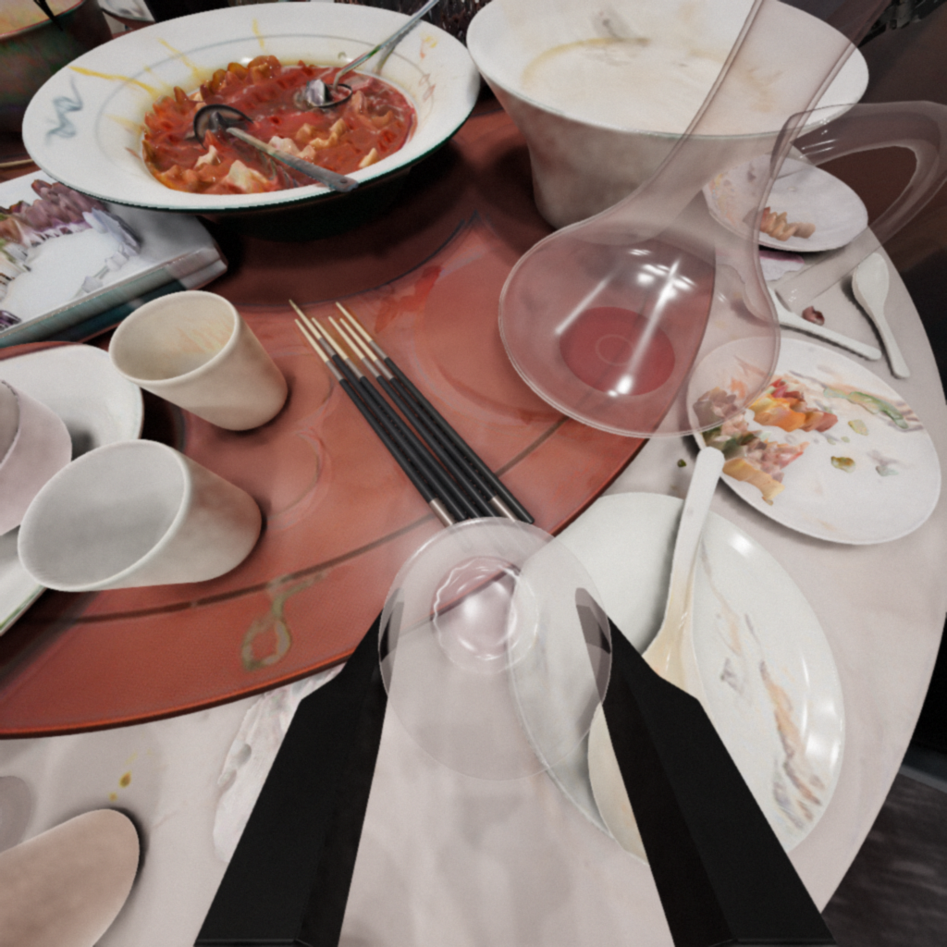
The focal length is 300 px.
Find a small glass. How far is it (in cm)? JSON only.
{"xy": [478, 629], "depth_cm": 12.3}
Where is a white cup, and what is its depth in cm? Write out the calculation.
Pixel: (97, 535)
Opposite edges: (131, 439), (143, 586)
Apparent size = √((143 − 131)² + (586 − 439)²) = 147 px
Actual size ≈ 7.4 cm
Distance from the camera = focal length × actual size / apparent size = 300 × 7.4 / 147 = 15.1 cm
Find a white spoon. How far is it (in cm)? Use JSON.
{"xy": [873, 288], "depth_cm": 35.0}
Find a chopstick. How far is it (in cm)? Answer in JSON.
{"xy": [443, 475], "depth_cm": 21.2}
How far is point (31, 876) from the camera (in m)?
0.14
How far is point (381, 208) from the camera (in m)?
0.31
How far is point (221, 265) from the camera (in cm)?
27.4
